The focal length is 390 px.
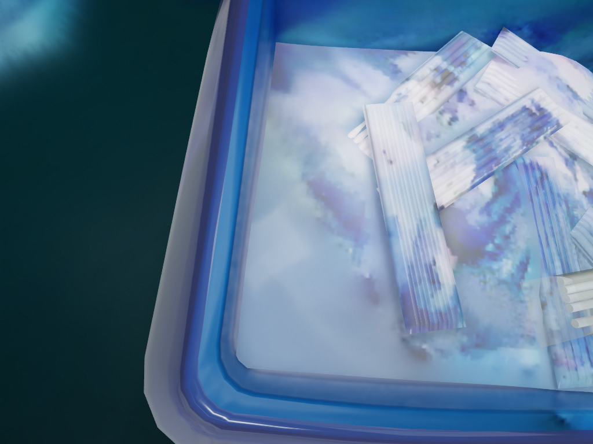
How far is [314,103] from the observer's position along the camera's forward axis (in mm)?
413

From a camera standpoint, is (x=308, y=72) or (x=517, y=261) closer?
(x=517, y=261)

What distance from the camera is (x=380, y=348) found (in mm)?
334

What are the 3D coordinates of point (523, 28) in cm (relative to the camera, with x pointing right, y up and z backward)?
(27.0, 23.1, -46.0)

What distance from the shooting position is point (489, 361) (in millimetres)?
339

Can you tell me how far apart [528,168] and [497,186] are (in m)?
0.044

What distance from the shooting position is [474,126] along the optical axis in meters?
0.397

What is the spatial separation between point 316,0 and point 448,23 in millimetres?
160

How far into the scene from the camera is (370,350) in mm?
333

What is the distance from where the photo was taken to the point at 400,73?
436 millimetres

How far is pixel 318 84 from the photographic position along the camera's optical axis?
427 mm

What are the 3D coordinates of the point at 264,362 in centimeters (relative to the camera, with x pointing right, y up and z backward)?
(-2.7, -11.7, -32.0)

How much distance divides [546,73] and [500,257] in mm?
231

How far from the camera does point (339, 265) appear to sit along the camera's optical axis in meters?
0.349

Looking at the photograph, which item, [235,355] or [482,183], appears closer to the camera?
[235,355]

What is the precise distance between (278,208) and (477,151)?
207 mm
